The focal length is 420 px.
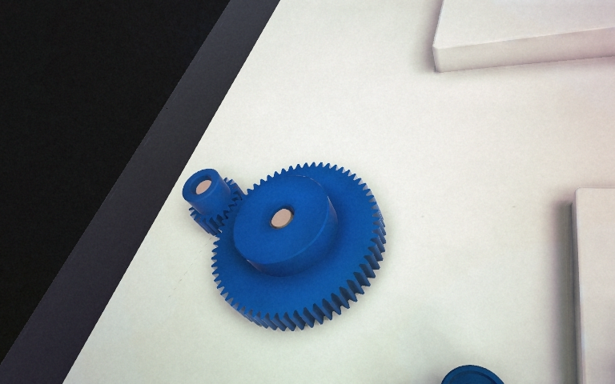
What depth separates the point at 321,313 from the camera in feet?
0.428

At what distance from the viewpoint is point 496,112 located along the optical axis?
0.157m

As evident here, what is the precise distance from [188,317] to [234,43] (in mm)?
192

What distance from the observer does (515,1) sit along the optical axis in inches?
6.68

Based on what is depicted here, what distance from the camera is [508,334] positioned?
0.111 meters

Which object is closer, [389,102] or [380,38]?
[389,102]

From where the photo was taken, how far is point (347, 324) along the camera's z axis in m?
0.129

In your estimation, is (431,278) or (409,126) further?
(409,126)

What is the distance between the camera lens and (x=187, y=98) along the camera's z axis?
0.258m

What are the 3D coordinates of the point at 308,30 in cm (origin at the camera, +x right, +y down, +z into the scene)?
(0.1, -9.2, 24.2)

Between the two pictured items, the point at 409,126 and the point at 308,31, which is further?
the point at 308,31

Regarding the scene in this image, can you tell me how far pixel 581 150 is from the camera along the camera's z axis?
0.135 m

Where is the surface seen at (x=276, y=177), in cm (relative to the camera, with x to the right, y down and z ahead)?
(-1.2, -0.6, 16.4)

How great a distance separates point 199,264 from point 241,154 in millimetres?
57

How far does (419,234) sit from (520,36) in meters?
0.085

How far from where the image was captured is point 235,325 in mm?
143

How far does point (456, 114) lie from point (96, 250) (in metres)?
0.173

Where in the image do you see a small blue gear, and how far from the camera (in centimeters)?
(207, 203), 15.9 centimeters
